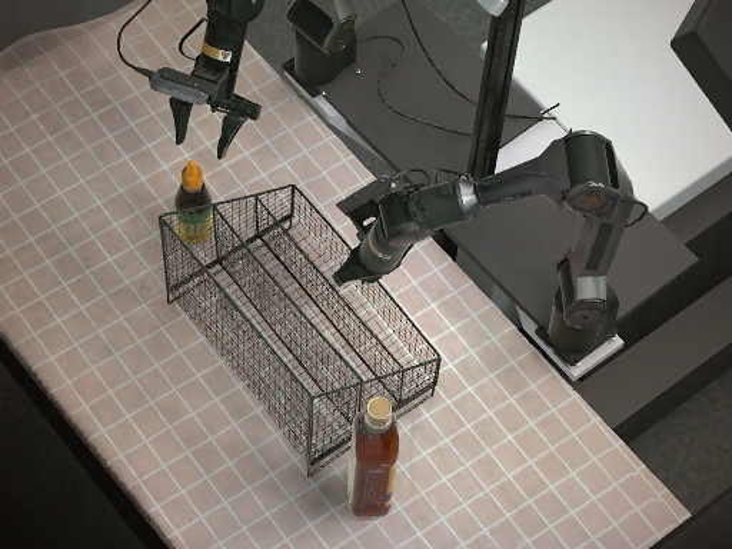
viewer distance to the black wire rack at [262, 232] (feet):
10
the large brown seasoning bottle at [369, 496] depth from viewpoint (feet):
9
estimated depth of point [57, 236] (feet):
10
